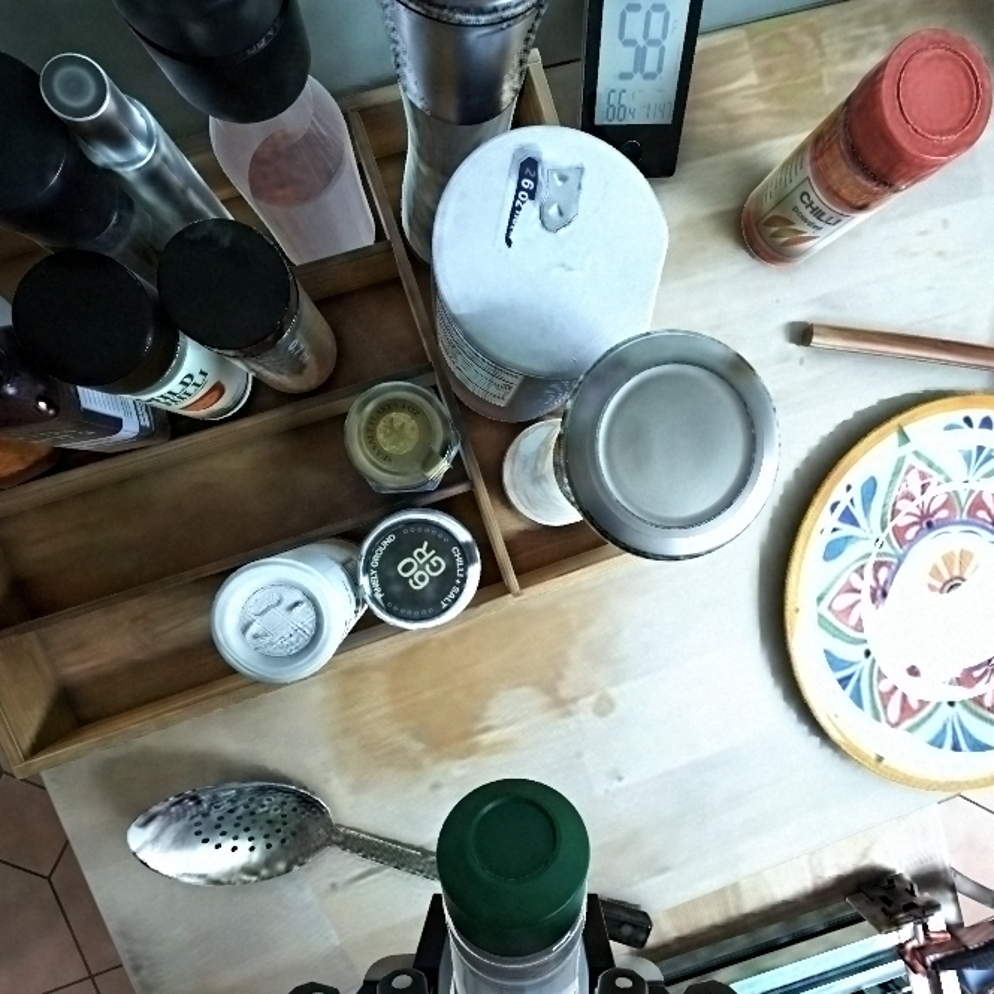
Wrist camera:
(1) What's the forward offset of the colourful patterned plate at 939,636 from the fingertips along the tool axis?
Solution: 20.8 cm
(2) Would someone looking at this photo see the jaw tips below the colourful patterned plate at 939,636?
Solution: Yes
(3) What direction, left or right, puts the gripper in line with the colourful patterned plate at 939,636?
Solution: Right
